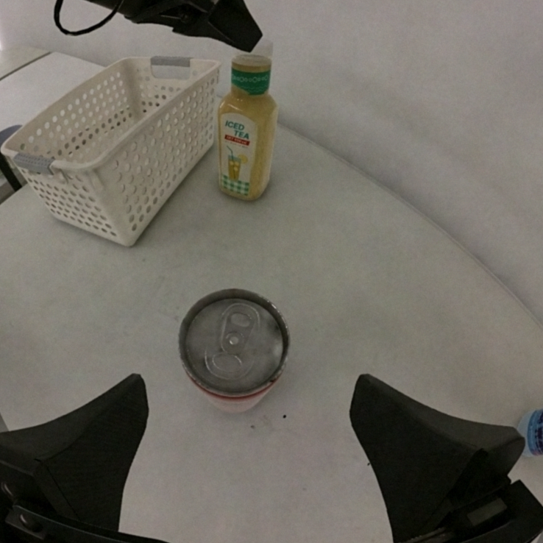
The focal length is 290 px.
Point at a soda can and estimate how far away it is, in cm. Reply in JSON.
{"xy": [251, 341], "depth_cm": 14.0}
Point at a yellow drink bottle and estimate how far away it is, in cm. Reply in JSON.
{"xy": [243, 180], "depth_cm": 35.0}
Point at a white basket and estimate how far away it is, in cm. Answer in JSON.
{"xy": [123, 179], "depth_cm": 25.7}
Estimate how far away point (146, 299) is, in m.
0.303
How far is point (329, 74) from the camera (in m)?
0.347
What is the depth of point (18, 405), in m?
0.226
